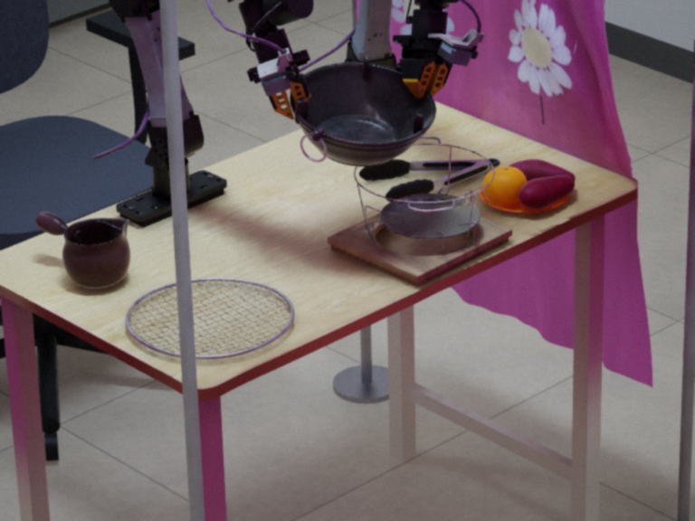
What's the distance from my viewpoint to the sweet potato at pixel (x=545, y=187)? 464 cm
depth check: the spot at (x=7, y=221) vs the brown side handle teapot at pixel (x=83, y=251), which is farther the spot at (x=7, y=221)
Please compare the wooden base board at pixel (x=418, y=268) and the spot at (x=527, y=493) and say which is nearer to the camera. the wooden base board at pixel (x=418, y=268)
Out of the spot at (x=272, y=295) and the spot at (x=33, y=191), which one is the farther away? the spot at (x=33, y=191)
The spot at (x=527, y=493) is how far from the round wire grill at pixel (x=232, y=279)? 106 cm
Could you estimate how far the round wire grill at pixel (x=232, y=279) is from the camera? 445 cm
